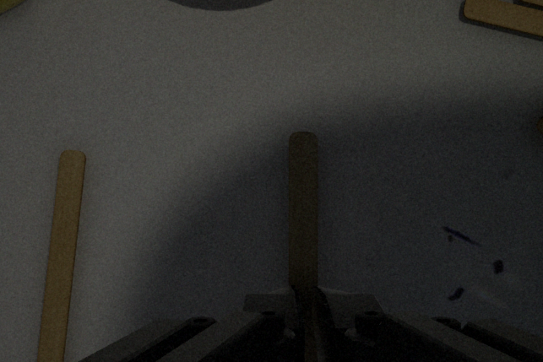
Quick check: fingertips to the popsicle stick located at (x=496, y=18), along the approach axis, how far? Reply in plain English.
4 cm more.
how much to nudge the hand left or right for the popsicle stick located at (x=496, y=18)
Reply in plain English.
I'd say 7 cm right.
Where does the popsicle stick located at (x=496, y=18) lie vertically with respect to the gripper's line of approach, according to the wrist camera? Reply in plain English.
Around 9 cm up, I think.
